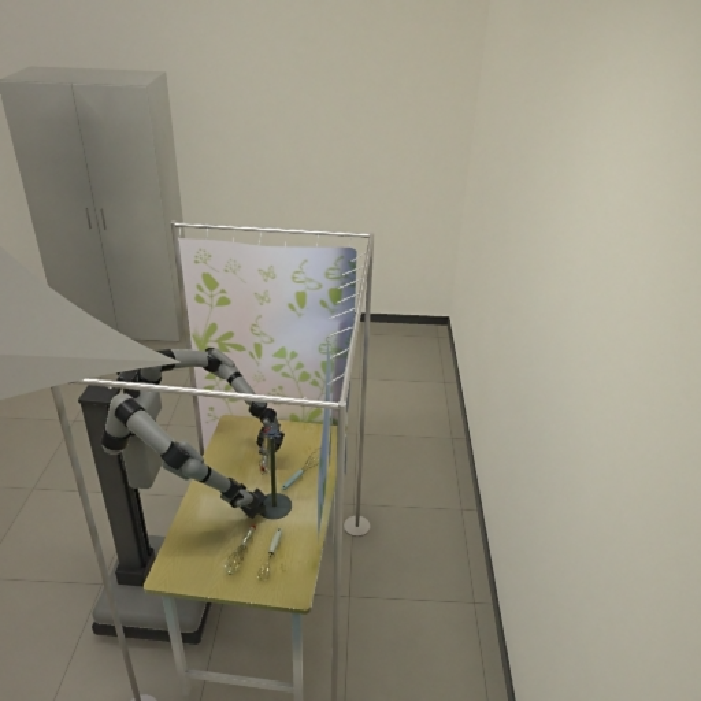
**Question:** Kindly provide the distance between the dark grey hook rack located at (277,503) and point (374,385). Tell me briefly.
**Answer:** It comes to 2.04 m.

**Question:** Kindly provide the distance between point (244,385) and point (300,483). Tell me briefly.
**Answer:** It comes to 0.48 m.

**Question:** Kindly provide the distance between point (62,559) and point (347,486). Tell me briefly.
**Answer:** It comes to 1.53 m.

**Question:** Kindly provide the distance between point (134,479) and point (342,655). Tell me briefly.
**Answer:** It comes to 1.22 m.

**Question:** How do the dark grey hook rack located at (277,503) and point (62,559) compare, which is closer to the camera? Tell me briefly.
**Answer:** The closer one is the dark grey hook rack located at (277,503).

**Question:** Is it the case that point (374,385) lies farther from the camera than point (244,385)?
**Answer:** Yep.

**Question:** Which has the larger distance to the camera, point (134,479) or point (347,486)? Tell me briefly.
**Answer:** Point (347,486) lies farther out.

